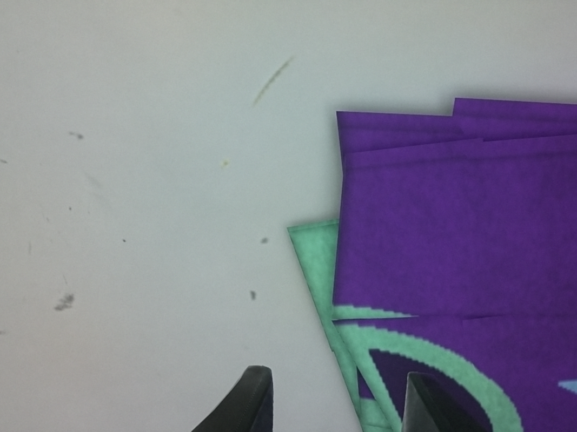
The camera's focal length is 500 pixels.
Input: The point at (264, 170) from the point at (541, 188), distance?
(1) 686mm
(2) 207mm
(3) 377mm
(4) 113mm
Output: (4)
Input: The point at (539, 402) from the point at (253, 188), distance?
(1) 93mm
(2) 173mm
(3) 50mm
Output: (2)
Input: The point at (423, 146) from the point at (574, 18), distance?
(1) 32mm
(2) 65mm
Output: (2)
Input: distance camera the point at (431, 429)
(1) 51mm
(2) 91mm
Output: (2)
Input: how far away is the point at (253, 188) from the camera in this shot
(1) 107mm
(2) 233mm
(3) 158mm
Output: (2)
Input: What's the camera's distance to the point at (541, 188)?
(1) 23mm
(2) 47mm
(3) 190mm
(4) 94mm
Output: (3)
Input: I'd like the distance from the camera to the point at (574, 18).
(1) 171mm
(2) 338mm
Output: (1)
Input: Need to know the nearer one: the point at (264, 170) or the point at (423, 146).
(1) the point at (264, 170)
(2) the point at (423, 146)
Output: (2)
